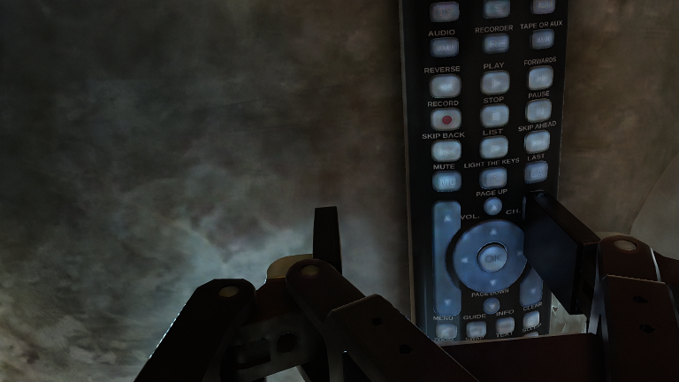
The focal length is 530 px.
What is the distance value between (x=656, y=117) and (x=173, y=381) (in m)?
0.17

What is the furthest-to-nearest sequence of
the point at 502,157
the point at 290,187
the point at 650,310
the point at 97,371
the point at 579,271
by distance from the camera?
the point at 97,371 > the point at 290,187 > the point at 502,157 > the point at 579,271 > the point at 650,310

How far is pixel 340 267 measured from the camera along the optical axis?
130 mm

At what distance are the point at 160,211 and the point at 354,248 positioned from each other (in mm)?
70

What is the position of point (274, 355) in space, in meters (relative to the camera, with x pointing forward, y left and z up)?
(0.119, 0.015, -0.037)

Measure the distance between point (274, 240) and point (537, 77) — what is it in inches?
4.04

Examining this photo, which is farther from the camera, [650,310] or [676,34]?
[676,34]

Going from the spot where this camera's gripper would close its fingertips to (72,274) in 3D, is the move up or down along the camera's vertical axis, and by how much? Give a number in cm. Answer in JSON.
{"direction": "down", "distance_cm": 2.0}

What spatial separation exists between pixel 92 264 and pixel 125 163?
0.04 m

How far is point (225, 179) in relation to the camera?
0.18 m

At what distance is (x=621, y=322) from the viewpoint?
9.1cm

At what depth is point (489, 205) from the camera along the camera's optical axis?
16.3cm

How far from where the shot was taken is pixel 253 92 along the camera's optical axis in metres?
0.17

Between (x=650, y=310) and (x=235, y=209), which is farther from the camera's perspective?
(x=235, y=209)

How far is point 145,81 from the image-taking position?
168 mm

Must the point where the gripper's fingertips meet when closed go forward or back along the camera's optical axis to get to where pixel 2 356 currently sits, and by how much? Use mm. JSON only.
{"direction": "forward", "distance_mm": 29}

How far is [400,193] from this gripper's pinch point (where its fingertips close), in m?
0.02

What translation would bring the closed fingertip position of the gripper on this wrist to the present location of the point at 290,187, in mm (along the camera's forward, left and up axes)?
(10, 45, 11)

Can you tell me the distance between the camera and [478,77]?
15.2 centimetres

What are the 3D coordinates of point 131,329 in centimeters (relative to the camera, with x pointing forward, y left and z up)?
(20.1, 7.9, -5.3)

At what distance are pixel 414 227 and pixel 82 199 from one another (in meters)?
0.11

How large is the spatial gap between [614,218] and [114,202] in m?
0.18

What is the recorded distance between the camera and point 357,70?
170mm

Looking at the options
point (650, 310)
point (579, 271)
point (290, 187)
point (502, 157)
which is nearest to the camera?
point (650, 310)

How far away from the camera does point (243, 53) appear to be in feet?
0.54

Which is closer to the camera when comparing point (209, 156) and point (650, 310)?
point (650, 310)

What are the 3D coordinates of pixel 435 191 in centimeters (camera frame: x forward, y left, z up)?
(16.3, -3.0, 0.0)
